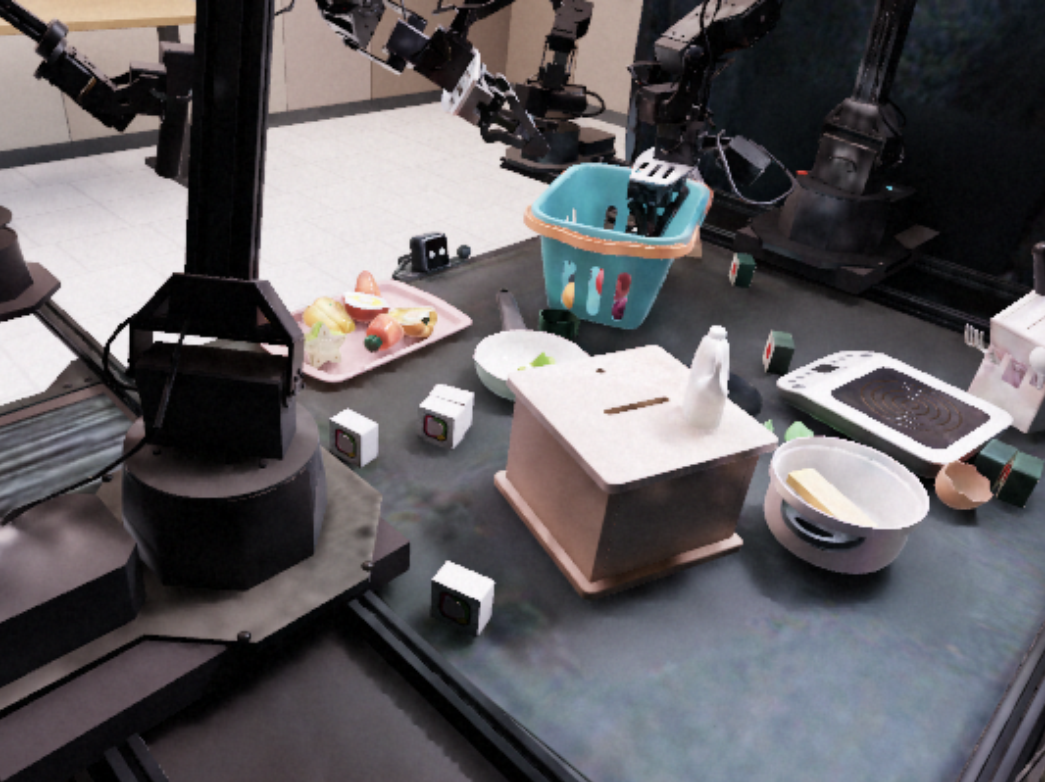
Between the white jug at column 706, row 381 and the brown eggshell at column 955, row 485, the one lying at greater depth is the brown eggshell.
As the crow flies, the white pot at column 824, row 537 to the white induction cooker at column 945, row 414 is 288 mm.
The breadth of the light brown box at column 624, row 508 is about 202 mm.
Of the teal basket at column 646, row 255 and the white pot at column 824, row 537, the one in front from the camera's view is the white pot.
